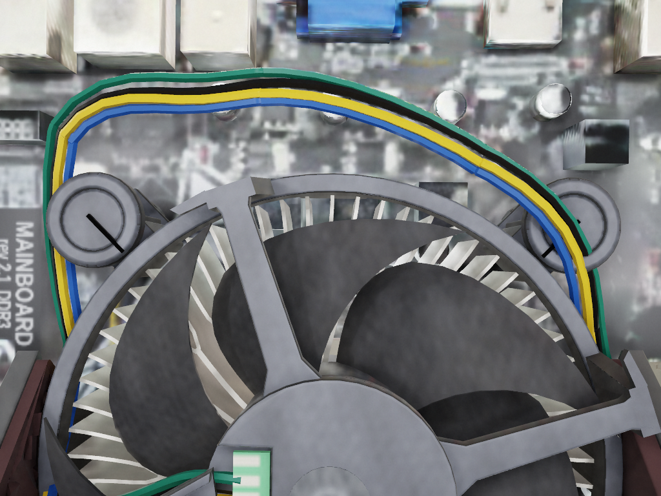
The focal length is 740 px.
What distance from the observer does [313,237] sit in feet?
0.349

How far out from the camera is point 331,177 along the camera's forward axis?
114 millimetres

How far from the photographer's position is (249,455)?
0.095m

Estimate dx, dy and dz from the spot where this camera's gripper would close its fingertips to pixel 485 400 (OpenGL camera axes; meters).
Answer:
(0.024, 0.002, 0.015)

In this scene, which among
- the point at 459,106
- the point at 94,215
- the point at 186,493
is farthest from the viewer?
the point at 459,106

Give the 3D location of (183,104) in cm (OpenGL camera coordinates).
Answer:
(-2.2, 2.2, -11.2)

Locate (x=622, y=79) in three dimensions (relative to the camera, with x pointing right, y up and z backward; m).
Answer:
(0.059, 0.034, -0.149)

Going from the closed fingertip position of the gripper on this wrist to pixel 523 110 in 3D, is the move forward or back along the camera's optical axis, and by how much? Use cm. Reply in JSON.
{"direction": "forward", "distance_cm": 2.3}

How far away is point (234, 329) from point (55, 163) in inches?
1.53

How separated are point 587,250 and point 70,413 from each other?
8.5 cm

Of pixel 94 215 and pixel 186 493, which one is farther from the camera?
pixel 94 215

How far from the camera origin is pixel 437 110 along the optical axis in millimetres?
141

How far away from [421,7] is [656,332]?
81 millimetres

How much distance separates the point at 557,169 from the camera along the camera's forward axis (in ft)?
0.491

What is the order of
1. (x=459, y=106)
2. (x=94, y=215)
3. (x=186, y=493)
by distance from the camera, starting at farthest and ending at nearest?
1. (x=459, y=106)
2. (x=94, y=215)
3. (x=186, y=493)

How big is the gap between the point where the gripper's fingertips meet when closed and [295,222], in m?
0.034

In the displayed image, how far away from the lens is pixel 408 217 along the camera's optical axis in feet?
0.491

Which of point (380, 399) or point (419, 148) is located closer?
point (380, 399)

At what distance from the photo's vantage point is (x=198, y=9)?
13.3 centimetres

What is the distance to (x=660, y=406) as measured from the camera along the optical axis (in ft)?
0.367

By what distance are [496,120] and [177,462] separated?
0.295 feet

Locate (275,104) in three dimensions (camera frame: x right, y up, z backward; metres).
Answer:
(-0.008, 0.022, -0.110)

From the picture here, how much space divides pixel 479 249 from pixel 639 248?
3.2cm

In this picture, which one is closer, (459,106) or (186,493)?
(186,493)

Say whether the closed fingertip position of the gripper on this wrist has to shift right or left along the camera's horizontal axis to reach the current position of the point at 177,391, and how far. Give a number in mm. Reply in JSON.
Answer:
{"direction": "left", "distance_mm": 21}

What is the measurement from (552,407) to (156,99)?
8.0 cm

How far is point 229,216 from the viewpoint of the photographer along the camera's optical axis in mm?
95
